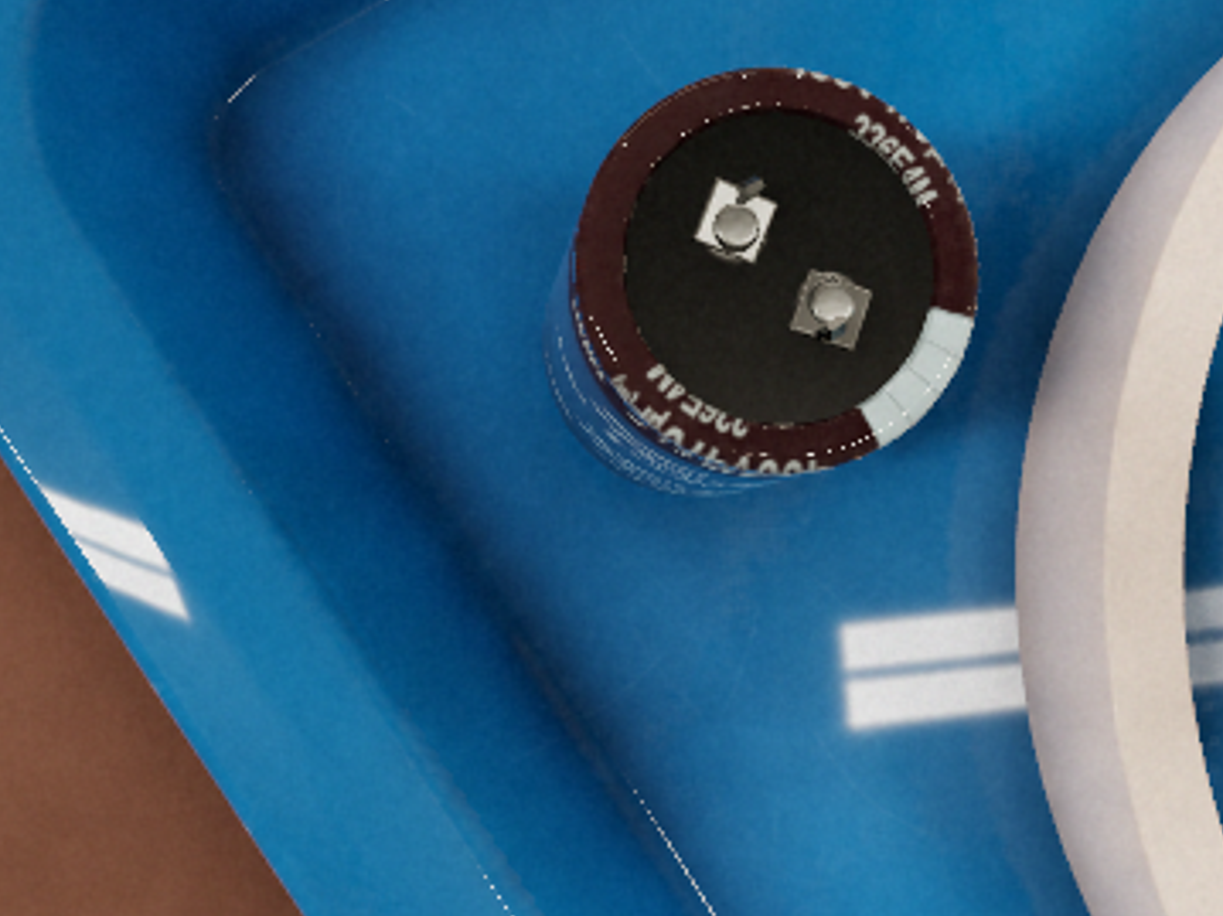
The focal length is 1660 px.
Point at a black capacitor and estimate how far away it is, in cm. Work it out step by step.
Position in the image: (734, 294)
Opposite edges: (575, 221), (959, 364)
Size in pixels = √((959 - 575)² + (364 - 221)²) = 410 px
Physical size ≈ 3.1 cm
Depth = focal length × physical size / size in pixels = 1660 × 3.1 / 410 = 12.6 cm
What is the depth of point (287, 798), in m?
0.136
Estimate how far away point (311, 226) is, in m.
0.168
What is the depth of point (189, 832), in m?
0.165
